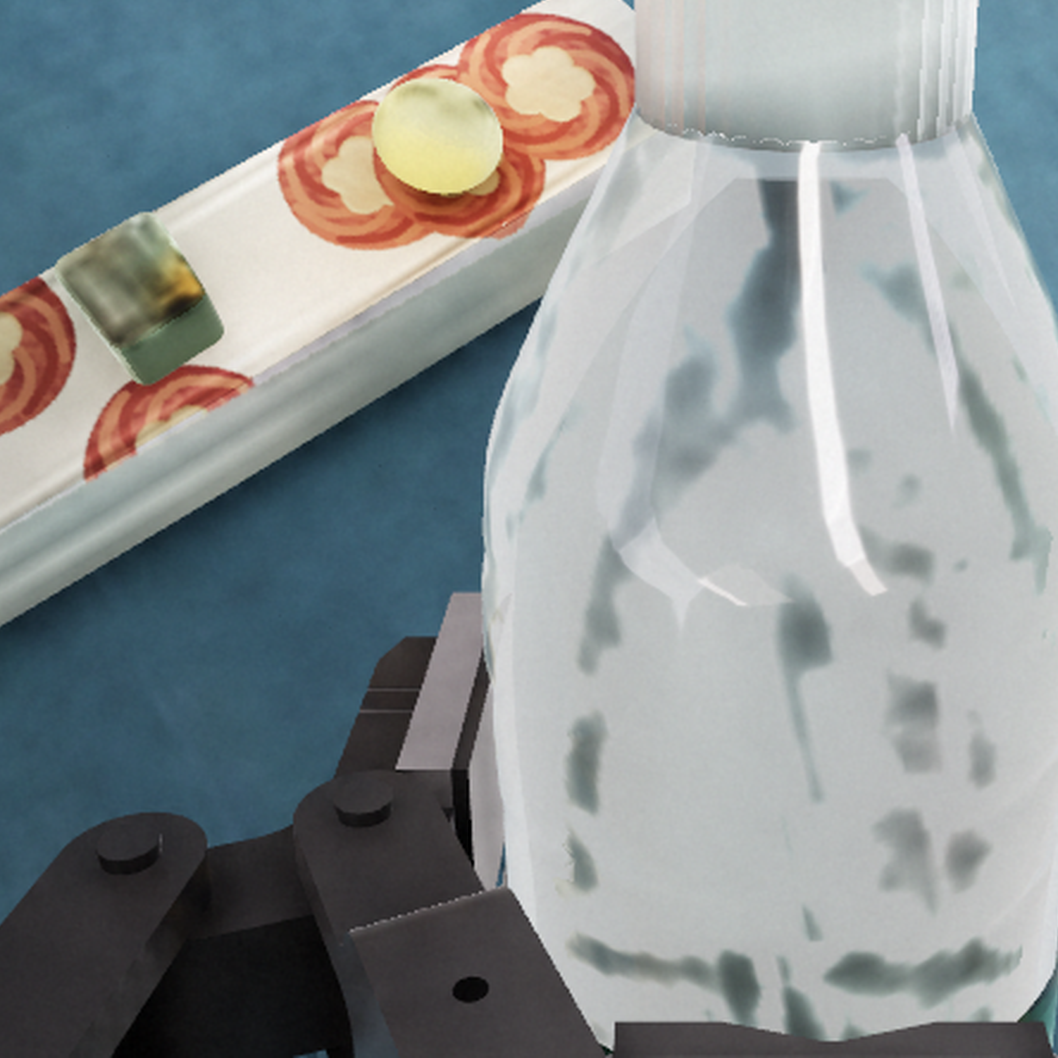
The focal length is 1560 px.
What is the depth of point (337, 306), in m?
0.297
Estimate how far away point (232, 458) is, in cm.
31.2
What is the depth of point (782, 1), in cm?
12.4
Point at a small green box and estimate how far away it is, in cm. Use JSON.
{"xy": [156, 332], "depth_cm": 27.5}
